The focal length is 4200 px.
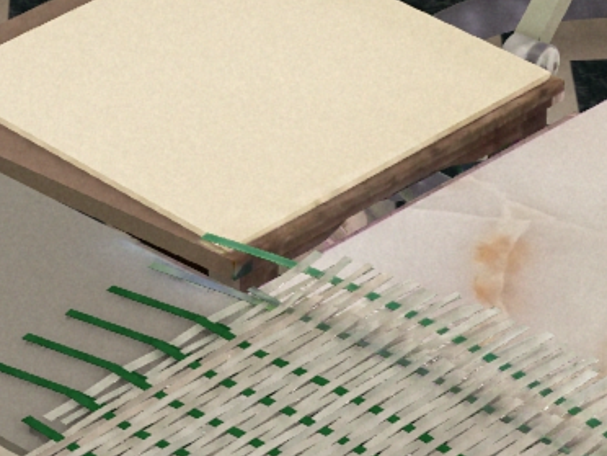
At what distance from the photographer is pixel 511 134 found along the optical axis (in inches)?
149.55

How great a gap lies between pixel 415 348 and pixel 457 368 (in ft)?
0.135

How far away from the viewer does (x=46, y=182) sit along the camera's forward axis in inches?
145.24

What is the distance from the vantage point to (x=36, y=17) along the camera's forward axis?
12.882 ft

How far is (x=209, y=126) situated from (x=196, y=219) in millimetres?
155

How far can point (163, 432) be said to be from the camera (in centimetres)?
306.0

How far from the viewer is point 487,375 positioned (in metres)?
3.128

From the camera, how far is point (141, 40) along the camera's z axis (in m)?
3.872

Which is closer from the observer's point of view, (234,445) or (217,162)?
(234,445)

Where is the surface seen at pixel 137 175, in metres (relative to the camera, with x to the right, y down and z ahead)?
(-0.145, -0.046, 3.671)

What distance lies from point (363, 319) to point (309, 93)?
622 millimetres

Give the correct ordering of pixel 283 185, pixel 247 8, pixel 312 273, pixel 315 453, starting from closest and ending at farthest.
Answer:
pixel 315 453, pixel 312 273, pixel 283 185, pixel 247 8

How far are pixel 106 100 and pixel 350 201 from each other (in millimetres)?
270

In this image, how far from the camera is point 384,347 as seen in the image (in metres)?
3.160

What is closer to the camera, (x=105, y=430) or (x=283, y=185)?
(x=105, y=430)

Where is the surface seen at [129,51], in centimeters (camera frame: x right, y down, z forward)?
(-15.9, -16.2, 385.5)

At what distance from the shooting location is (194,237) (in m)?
3.598

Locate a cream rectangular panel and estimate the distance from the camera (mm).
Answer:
(315, 87), 3795 mm

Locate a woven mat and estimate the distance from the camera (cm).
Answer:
(364, 429), 306.2 cm
